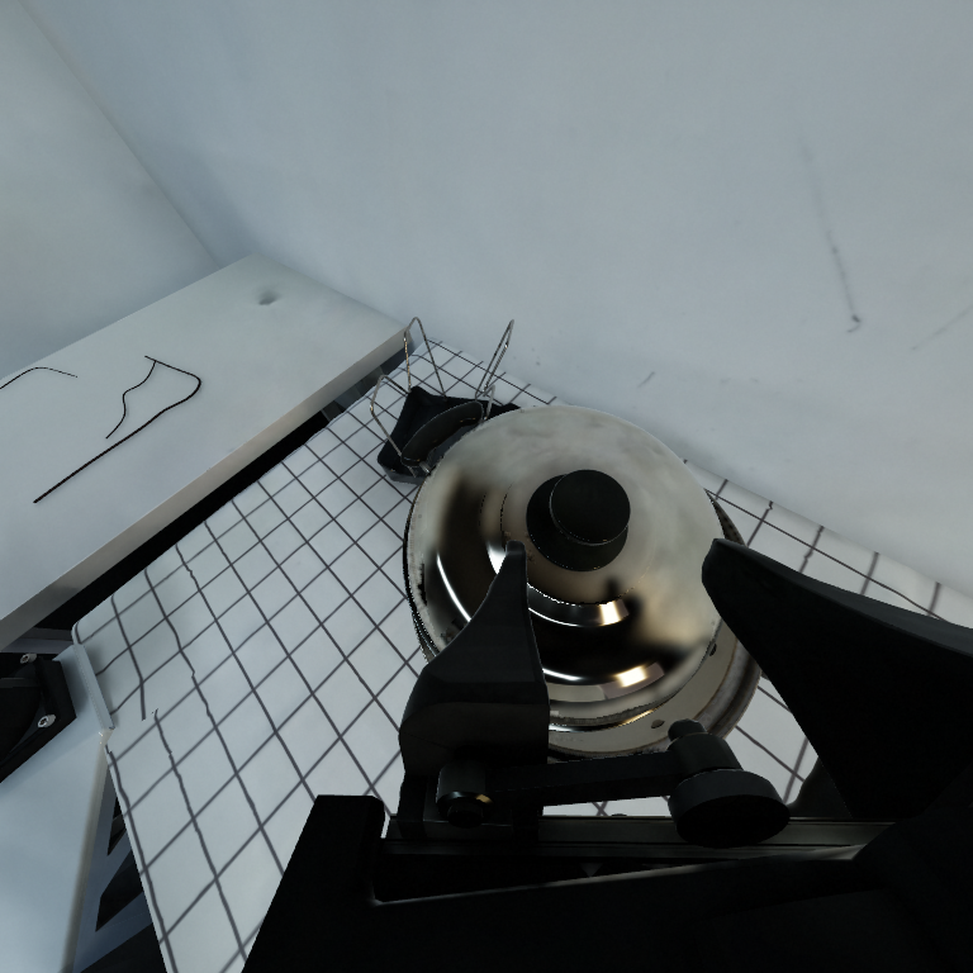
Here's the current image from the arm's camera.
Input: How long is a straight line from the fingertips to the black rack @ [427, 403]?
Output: About 408 millimeters straight-line.
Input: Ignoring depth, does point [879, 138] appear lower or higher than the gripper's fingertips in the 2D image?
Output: In the 2D image, point [879, 138] appears higher than the gripper's fingertips.
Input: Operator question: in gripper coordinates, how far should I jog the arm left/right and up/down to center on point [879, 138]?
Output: It's 153 millimeters right and 175 millimeters up in the gripper's frame.
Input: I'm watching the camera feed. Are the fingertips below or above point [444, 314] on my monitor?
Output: The fingertips appear below point [444, 314] in the image.
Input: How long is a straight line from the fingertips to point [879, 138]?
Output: About 265 millimeters straight-line.
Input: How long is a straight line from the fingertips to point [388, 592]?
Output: About 283 millimeters straight-line.
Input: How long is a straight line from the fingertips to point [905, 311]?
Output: About 268 millimeters straight-line.
